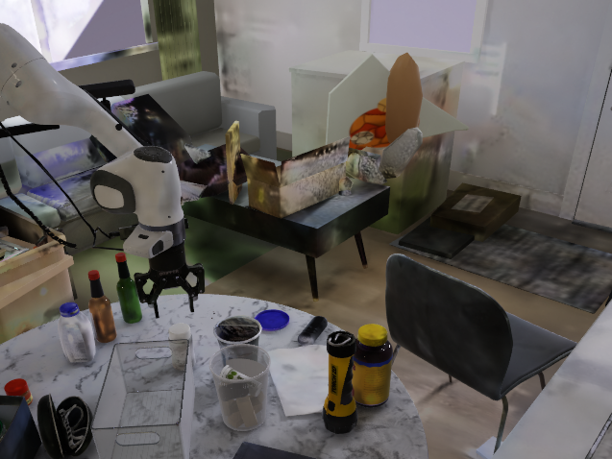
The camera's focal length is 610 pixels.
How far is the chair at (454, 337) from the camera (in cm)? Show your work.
True size: about 45.4 cm
Endpoints: (386, 286), (517, 385)
Apparent size = sqrt((517 - 386)^2 + (385 - 286)^2) = 164 px
Depth = focal length * true size / apparent size = 610 * 45.4 / 164 = 168.9 cm
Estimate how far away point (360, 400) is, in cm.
121.5
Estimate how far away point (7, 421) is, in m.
1.161
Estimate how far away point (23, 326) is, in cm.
169.7
